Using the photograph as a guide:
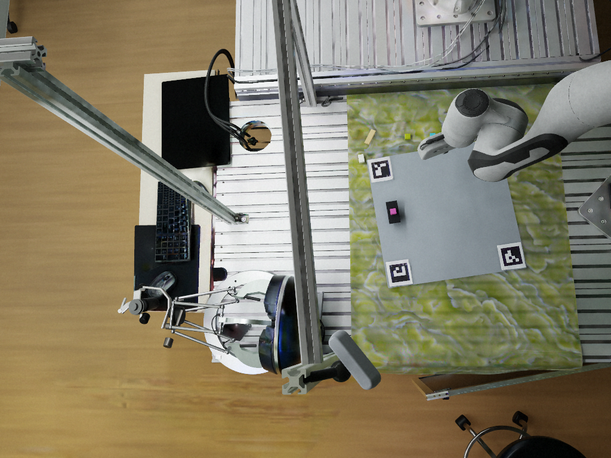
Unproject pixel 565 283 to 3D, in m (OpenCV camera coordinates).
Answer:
(0.706, 0.148, 1.444)

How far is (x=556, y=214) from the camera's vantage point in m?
1.482

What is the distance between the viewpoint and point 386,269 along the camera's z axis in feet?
4.930

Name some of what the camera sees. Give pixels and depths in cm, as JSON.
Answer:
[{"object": "laptop", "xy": [191, 139], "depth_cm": 162.9}]

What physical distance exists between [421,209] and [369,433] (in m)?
1.071

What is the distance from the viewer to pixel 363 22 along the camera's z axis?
1.582 meters

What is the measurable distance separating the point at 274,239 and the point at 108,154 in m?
1.313

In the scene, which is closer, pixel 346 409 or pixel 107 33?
pixel 346 409

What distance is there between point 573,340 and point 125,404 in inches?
69.58

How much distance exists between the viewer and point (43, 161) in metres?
2.530

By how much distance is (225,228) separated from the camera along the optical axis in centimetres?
158.3

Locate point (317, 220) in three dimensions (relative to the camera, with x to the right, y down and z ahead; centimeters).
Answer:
(3.6, -2.4, 155.6)

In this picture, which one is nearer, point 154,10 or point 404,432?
point 404,432

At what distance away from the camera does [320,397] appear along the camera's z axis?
7.155ft

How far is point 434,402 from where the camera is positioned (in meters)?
2.129

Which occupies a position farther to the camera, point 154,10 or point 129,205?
point 154,10

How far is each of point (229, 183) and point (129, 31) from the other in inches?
57.10

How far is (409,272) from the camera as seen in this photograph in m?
1.492
